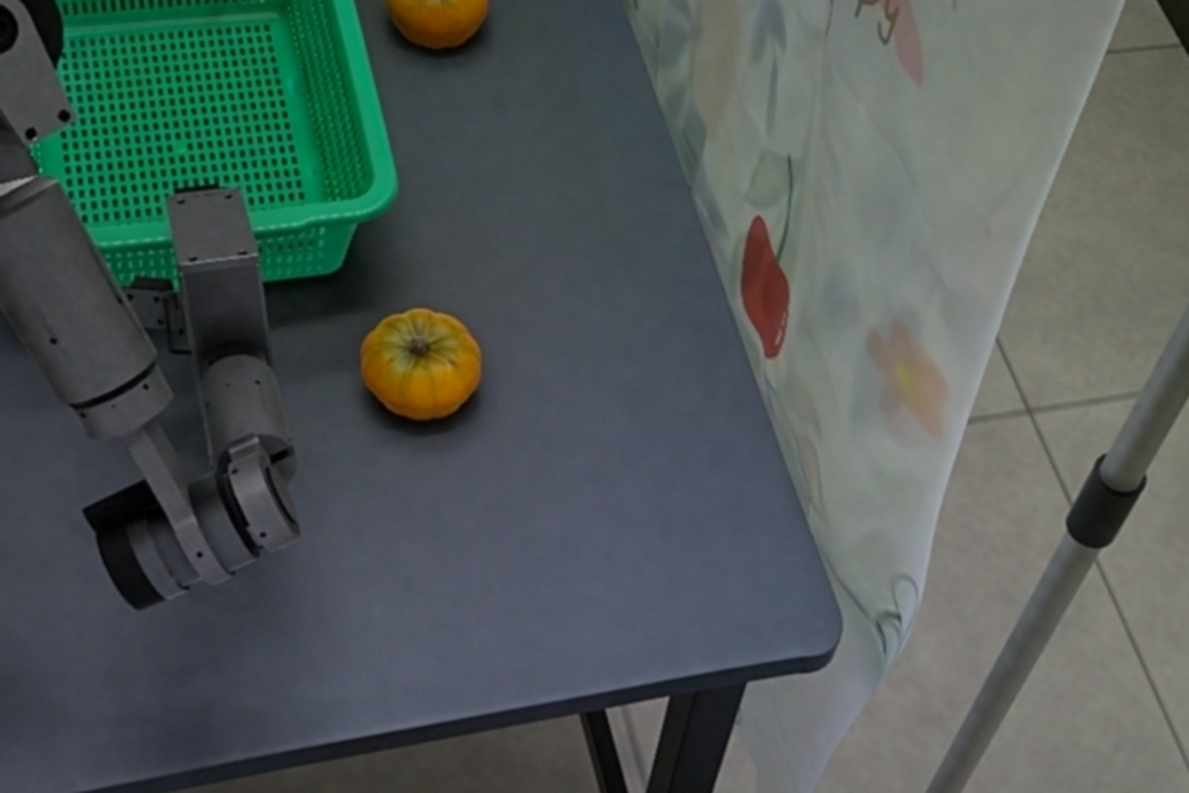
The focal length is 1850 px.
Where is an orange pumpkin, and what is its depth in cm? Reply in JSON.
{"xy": [422, 349], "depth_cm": 122.6}
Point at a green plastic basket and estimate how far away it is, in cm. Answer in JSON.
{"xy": [336, 101], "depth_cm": 132.3}
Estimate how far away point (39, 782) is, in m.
1.08
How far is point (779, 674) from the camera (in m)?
1.21
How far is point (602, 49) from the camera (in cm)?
148.8
